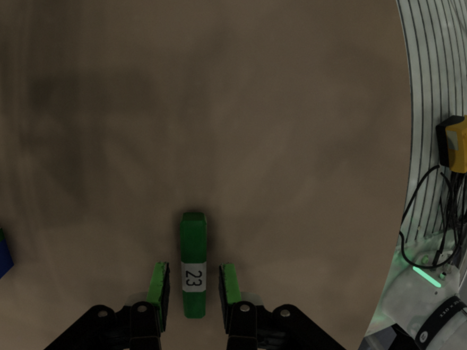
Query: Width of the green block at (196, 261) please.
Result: 16 millimeters
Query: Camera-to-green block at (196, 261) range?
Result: 148 millimeters
